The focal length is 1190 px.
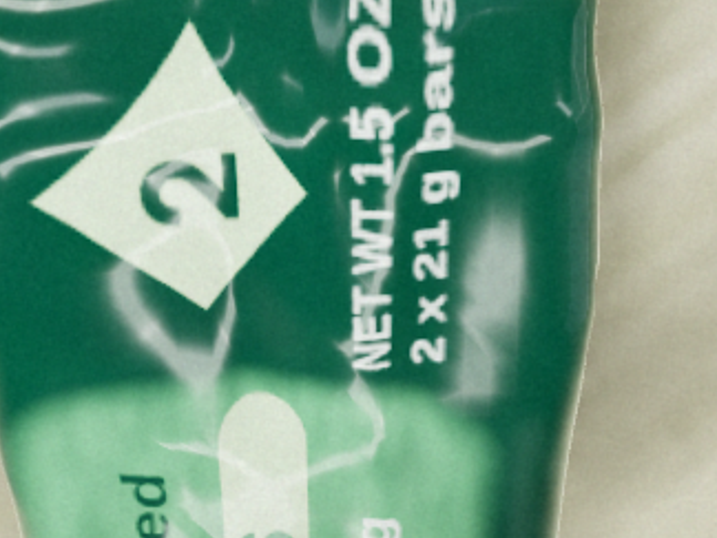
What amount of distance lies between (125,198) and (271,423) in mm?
19

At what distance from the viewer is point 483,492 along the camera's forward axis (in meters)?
0.082

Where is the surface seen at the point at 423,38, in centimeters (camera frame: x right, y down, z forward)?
(0.4, -1.3, 6.6)

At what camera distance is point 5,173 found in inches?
2.64

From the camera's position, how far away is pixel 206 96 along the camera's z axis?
66mm

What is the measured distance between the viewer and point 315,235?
0.228 ft

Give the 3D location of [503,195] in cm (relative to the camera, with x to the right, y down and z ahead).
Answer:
(0.8, -0.4, 7.0)

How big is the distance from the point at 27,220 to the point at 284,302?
1.6 cm

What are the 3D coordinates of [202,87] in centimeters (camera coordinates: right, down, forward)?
(-0.9, -1.0, 6.6)

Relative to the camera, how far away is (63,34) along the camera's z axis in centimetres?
6.6

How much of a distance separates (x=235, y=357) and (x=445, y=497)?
0.018 meters

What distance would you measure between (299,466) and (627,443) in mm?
43

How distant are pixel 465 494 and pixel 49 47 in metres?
0.041

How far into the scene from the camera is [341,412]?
0.077 metres

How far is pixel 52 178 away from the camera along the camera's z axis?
6.7cm

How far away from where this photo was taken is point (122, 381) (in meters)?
0.075

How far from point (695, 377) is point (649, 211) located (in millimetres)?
19

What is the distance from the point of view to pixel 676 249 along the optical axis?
99 mm
